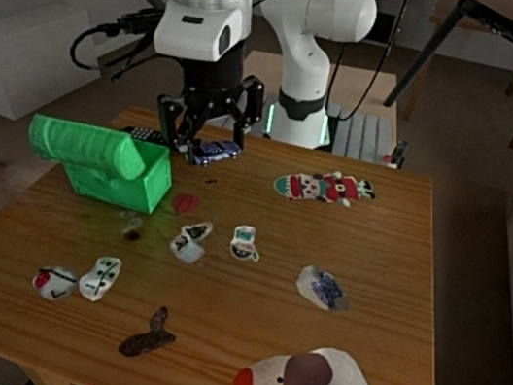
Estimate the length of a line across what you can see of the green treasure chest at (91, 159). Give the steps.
True size ≈ 19.6 cm
Edge pixels: (30, 142), (170, 182)
Size in the image = √((170 − 30)² + (182 − 142)²) = 146 px
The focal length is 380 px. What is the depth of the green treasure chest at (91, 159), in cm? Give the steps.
Depth = focal length × true size / size in the image = 380 × 19.6 / 146 = 51.0 cm
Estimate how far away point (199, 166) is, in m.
0.66
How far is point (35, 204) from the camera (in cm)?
56.3
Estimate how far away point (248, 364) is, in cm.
40.8
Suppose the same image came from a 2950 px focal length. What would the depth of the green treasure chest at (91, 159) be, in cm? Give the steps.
Depth = focal length × true size / size in the image = 2950 × 19.6 / 146 = 396.0 cm
